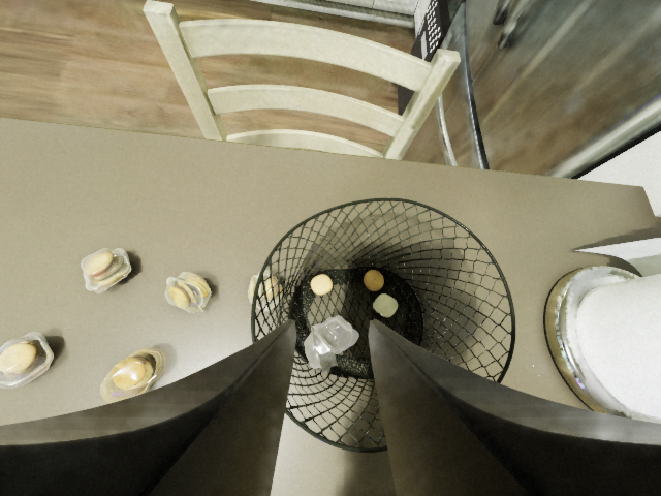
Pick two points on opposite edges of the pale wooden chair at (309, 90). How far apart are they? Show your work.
True size ≈ 44.0 cm
Edges: (171, 68), (431, 110)
Size in the image = sqrt((431 - 171)^2 + (110 - 68)^2) = 263 px
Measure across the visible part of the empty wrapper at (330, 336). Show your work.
True size ≈ 5.2 cm
Edges: (309, 362), (345, 320)
Size in the image = sqrt((345 - 309)^2 + (362 - 320)^2) = 55 px
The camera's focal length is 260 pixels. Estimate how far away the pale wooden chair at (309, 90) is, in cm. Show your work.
Depth = focal length * true size / size in the image = 260 * 44.0 / 263 = 43.5 cm
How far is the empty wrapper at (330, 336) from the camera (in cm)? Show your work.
Depth = focal length * true size / size in the image = 260 * 5.2 / 55 = 24.6 cm
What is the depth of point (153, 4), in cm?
36.3
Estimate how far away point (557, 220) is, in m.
0.369
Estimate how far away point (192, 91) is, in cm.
45.3
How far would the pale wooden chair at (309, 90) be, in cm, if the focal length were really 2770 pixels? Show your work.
Depth = focal length * true size / size in the image = 2770 * 44.0 / 263 = 463.4 cm
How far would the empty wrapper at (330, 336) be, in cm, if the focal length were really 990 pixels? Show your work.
Depth = focal length * true size / size in the image = 990 * 5.2 / 55 = 93.6 cm
